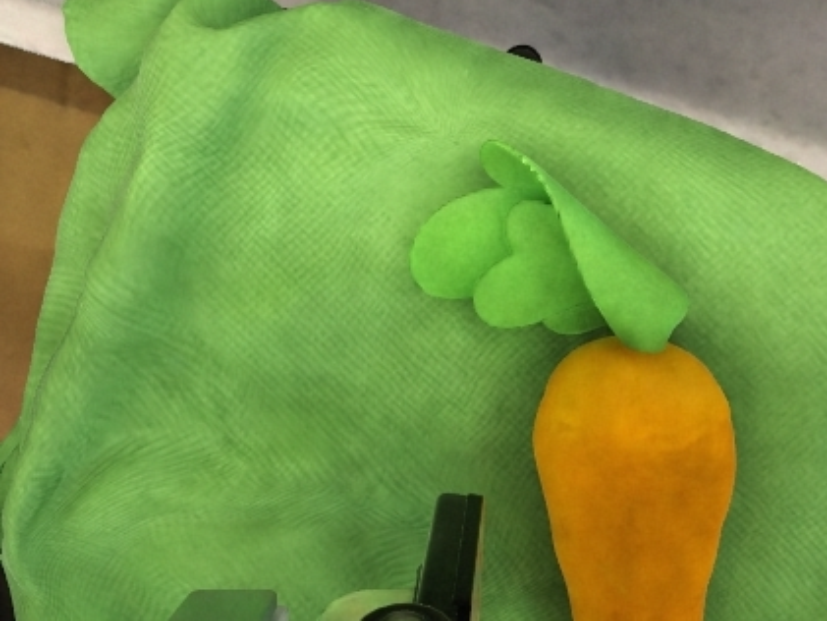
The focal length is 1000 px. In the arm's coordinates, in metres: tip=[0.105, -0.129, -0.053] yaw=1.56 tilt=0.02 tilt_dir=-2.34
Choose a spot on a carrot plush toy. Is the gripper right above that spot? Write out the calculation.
Carrot plush toy: pixel (666, 500)
Where the gripper would land: (667, 464)
Offset right in the image ≈ 0.001 m
Offset up in the image ≈ -0.008 m
Image right, in the arm's axes = (cos(yaw), sin(yaw)) = (cos(1.56), sin(1.56)) = (0.011, 1.000)
Image up, in the arm's axes = (-sin(yaw), cos(yaw)) = (-1.000, 0.011)
Move = offset right * image right + offset up * image up = 0.001 * (0.011, 1.000) + (-0.008) * (-1.000, 0.011) = (0.008, 0.001) m
New position = tip + move = (0.105, -0.129) + (0.008, 0.001) = (0.113, -0.128) m
Length of the move = sqrt(0.008^2 + 0.001^2) = 0.008 m
Lined up (within 0.02 m)? 0.008 < 0.02, so yes
